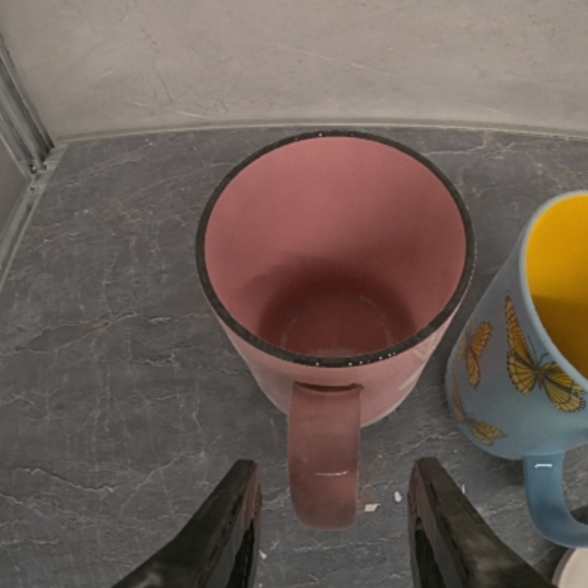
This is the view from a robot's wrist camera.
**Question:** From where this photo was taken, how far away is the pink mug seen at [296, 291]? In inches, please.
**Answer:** Around 9.1 inches.

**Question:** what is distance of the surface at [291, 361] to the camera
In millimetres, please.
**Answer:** Around 109 millimetres.

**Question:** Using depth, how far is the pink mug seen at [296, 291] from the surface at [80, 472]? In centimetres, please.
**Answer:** Around 16.4 centimetres.

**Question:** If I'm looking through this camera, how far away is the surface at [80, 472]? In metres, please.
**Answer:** Around 0.212 metres.

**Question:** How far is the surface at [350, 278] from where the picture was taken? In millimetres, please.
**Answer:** Around 229 millimetres.

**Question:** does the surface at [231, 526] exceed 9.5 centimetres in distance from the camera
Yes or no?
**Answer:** No.

